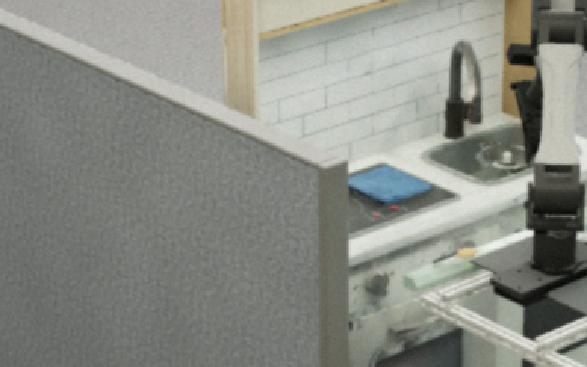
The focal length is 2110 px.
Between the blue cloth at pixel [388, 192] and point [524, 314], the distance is 0.33 meters.
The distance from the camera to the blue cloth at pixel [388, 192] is 3.35 meters.
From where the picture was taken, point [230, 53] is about 3.24 meters away.
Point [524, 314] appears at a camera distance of 3.47 meters.
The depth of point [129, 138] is 3.24 meters.
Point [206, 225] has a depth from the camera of 3.13 meters.
